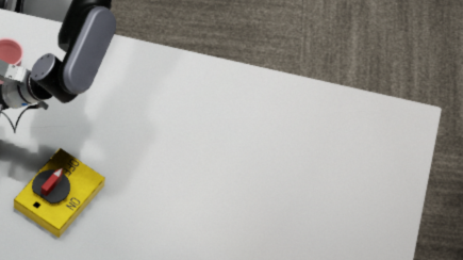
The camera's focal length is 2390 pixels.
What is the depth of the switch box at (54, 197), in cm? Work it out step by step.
Actual size ≈ 14.8 cm
Opposite edges: (34, 221), (84, 164)
Size in pixels = √((84 − 34)² + (221 − 164)²) = 76 px
Distance = focal length × actual size / size in pixels = 2390 × 14.8 / 76 = 465.4 cm
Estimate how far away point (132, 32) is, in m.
5.621
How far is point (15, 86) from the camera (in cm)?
435.0
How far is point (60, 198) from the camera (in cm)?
445.3
